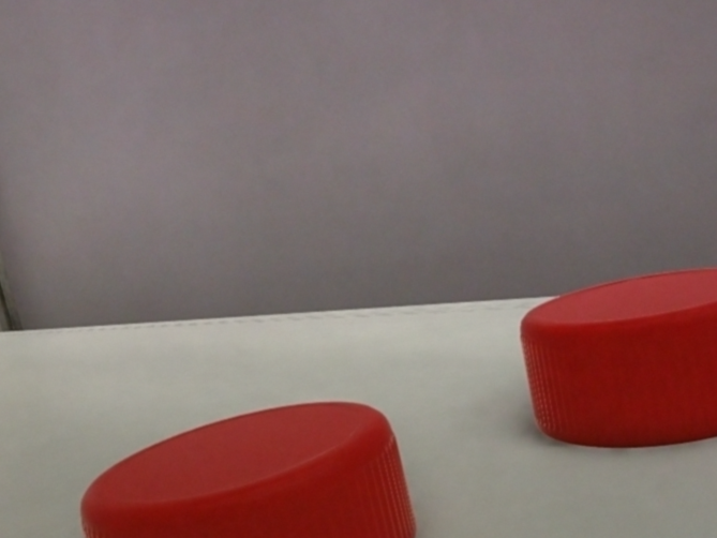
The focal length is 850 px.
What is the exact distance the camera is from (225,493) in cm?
6.9

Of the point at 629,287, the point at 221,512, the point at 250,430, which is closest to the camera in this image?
the point at 221,512

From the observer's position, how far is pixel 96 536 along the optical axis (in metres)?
0.073

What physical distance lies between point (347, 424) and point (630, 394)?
0.102ft

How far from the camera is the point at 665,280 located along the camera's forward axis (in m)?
0.109

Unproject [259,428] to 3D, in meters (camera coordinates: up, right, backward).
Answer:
(-0.017, -0.010, -0.088)

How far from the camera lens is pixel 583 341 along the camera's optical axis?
0.301 ft

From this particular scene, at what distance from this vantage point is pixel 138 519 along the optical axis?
7.0 cm

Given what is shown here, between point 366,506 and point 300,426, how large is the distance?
0.015 m

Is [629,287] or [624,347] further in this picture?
[629,287]

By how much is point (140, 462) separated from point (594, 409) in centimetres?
4.8

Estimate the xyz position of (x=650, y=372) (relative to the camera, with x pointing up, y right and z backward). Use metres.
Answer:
(-0.011, 0.031, -0.088)

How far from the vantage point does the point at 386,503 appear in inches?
2.96

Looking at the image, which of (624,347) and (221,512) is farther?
(624,347)

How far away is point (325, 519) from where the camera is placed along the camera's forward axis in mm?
70

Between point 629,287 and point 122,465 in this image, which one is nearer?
point 122,465

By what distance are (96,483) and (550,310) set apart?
0.057 meters

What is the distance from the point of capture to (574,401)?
0.094 meters

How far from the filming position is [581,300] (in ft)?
0.354

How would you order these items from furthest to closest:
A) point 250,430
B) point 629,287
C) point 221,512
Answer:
point 629,287 → point 250,430 → point 221,512

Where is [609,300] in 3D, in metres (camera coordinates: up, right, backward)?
(-0.004, 0.031, -0.104)
